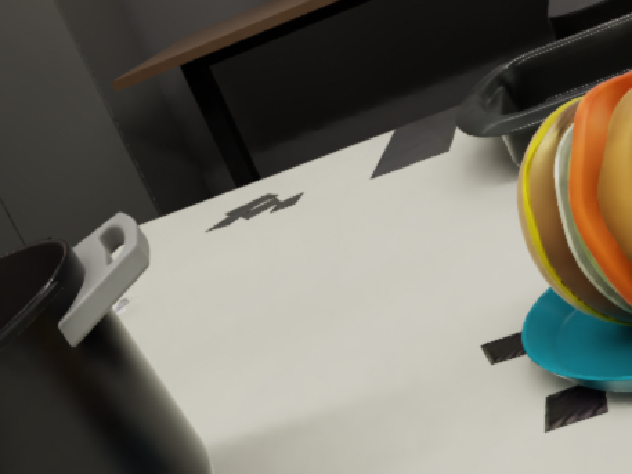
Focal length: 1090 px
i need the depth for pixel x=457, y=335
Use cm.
That's 37.4 cm.
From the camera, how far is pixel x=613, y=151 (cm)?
It's 26.9 cm away.
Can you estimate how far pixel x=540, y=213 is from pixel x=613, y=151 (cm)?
Somewhere around 3.4 cm.
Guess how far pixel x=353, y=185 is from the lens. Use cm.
Roughly 62.9 cm.
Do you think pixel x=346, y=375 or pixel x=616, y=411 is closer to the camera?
Pixel x=616, y=411, I think.
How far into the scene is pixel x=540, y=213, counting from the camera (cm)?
Approximately 29.6 cm.
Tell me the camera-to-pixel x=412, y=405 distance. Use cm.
Maybe 33.9 cm.
